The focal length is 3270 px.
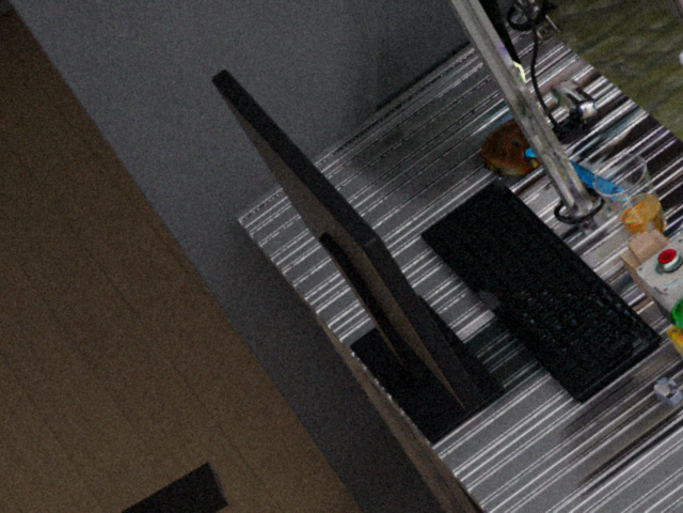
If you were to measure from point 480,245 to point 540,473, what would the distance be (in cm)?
43.5

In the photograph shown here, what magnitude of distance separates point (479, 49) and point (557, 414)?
46.0 centimetres

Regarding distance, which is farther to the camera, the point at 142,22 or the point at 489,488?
the point at 142,22

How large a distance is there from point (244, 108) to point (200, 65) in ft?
1.532

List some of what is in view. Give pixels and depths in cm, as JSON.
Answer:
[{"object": "computer screen", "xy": [464, 387], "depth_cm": 391.8}, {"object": "keyboard", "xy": [517, 275], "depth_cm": 421.6}, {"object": "clear cup", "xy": [621, 190], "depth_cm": 417.8}]

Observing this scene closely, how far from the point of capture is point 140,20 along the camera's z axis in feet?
14.628

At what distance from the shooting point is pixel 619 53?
4.481m

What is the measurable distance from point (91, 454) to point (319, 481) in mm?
515

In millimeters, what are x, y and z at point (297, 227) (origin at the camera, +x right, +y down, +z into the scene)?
(-62, -41, 4544)

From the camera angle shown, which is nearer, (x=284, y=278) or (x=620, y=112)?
(x=620, y=112)

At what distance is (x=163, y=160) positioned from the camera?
15.000 feet

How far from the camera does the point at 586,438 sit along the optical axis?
156.36 inches

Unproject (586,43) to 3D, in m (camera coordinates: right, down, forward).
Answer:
(0.340, -0.295, 4.533)

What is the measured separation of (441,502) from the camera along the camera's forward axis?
4.957 metres

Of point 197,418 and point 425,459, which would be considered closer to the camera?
point 425,459

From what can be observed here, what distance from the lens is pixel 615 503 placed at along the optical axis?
3869 millimetres

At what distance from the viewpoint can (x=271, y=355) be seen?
15.733 ft

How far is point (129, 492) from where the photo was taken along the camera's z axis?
5.536 metres
